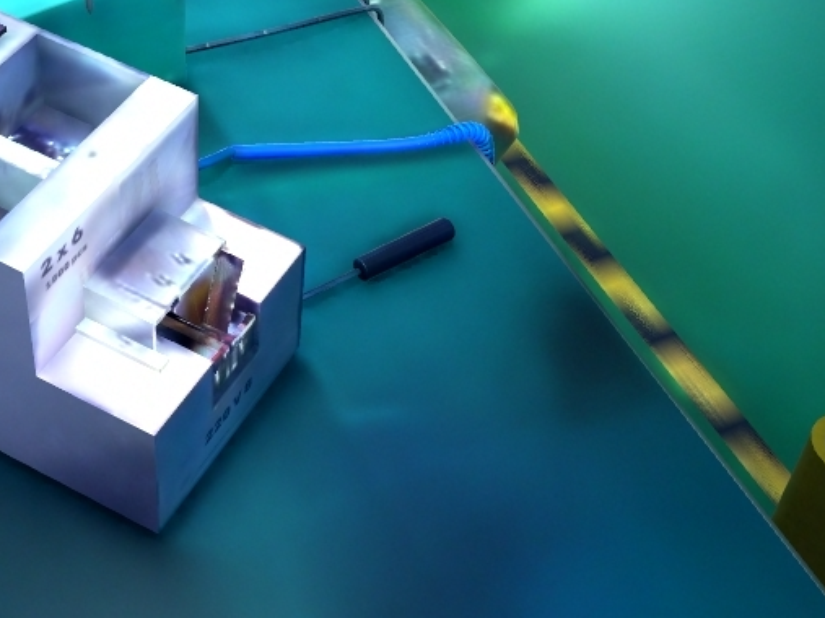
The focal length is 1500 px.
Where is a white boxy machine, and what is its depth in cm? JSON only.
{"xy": [26, 238], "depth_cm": 59.3}
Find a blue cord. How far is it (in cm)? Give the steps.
Location: (479, 130)
Endpoints: (224, 148), (492, 142)
Span in pixels = √((492 − 224)² + (148 − 142)²) = 268 px
True span ≈ 15.8 cm
Distance = focal length × true span / span in pixels = 1500 × 15.8 / 268 = 88.4 cm
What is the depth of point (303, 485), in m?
0.691
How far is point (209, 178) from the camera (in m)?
0.829
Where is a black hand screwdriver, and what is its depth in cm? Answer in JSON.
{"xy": [433, 231], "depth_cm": 79.7}
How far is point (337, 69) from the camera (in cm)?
90.6
